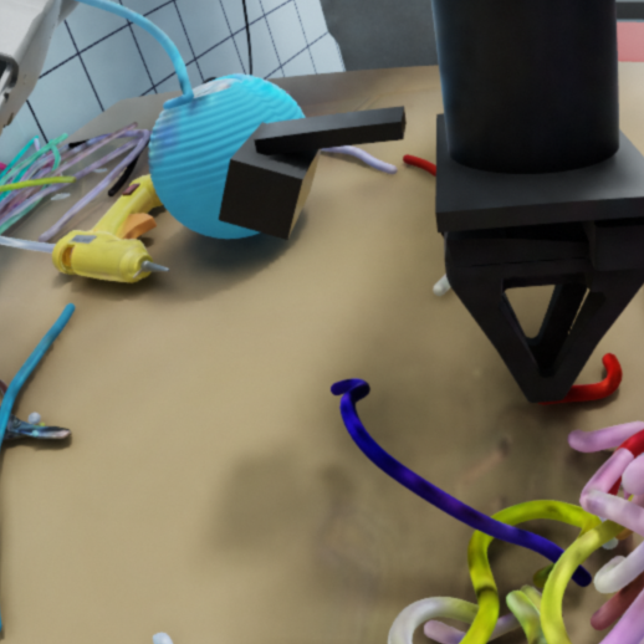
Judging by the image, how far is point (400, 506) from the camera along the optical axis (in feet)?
0.795

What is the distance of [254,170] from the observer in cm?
20.3

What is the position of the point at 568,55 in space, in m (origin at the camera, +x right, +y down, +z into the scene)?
(0.066, -0.073, 0.161)

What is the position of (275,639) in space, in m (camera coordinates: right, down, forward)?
(-0.019, 0.111, 0.215)

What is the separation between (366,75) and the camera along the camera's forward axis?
2.026 ft

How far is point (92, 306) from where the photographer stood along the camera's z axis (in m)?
0.425

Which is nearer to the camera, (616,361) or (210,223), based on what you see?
(616,361)

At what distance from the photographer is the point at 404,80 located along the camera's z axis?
0.579m

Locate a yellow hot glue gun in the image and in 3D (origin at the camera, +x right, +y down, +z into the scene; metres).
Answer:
(95, 249), at (-0.155, -0.048, 0.430)

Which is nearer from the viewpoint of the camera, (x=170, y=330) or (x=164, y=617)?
(x=164, y=617)

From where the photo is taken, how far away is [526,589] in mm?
178

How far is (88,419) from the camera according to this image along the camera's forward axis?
0.337 metres

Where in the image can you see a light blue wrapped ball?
[211,138]

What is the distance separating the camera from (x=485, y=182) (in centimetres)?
18.1

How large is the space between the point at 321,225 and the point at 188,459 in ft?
0.600

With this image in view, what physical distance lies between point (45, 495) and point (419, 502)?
7.33 inches

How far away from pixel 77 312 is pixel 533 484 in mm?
317

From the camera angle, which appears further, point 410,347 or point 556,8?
point 410,347

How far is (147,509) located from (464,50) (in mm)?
224
